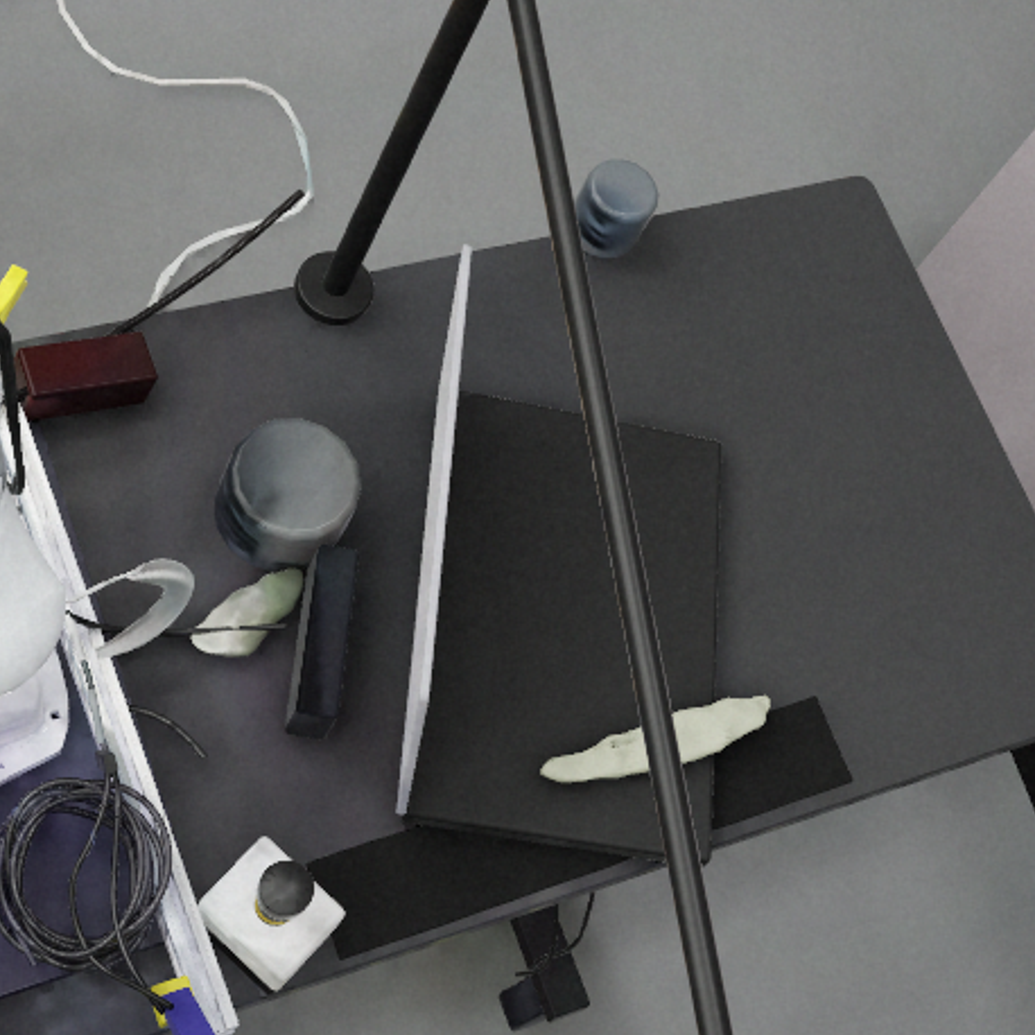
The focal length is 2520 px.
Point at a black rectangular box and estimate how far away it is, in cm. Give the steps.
Position in the image: (310, 719)
Edge pixels: (309, 738), (336, 547)
Size in the image = sqrt((336 - 309)^2 + (738 - 547)^2) = 193 px
Actual size: about 15.2 cm
Distance = focal length * actual size / size in the image = 2520 * 15.2 / 193 = 198.5 cm
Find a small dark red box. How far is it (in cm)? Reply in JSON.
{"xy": [80, 371], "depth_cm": 204.2}
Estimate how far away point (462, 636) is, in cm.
206.3
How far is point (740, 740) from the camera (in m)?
2.111
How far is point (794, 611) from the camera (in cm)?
220.1
